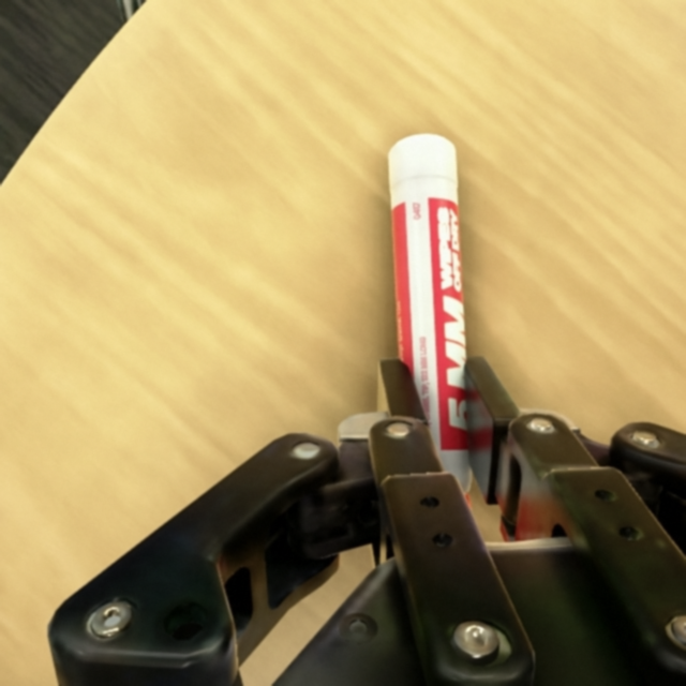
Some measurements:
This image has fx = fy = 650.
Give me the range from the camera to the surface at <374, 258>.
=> ~187 millimetres
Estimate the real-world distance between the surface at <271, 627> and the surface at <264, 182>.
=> ~123 millimetres
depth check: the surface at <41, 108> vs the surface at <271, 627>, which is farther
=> the surface at <41, 108>
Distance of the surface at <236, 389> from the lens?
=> ~180 millimetres
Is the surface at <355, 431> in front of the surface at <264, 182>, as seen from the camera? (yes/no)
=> yes
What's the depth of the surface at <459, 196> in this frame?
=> ~191 millimetres
